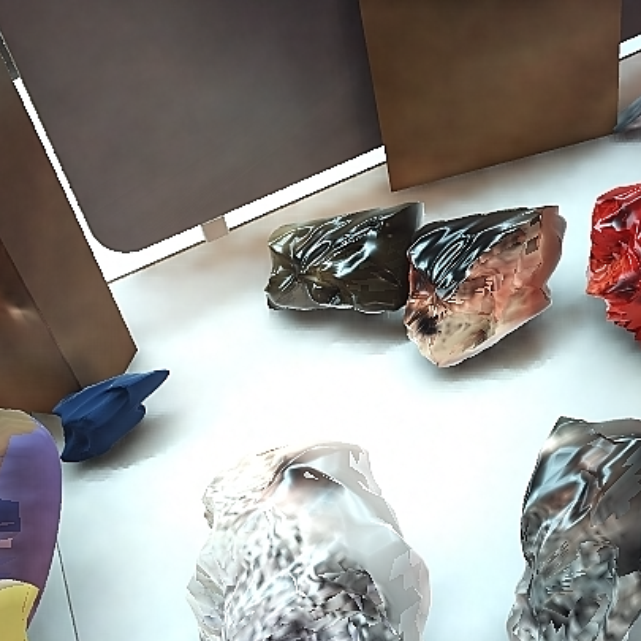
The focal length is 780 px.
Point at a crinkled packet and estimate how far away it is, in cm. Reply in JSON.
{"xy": [478, 295], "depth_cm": 46.7}
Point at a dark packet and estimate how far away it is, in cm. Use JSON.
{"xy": [312, 263], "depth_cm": 53.7}
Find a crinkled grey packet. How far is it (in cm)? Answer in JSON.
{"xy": [618, 505], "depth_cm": 31.0}
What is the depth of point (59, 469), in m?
0.393
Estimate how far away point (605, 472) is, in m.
0.313
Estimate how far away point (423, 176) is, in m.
0.667
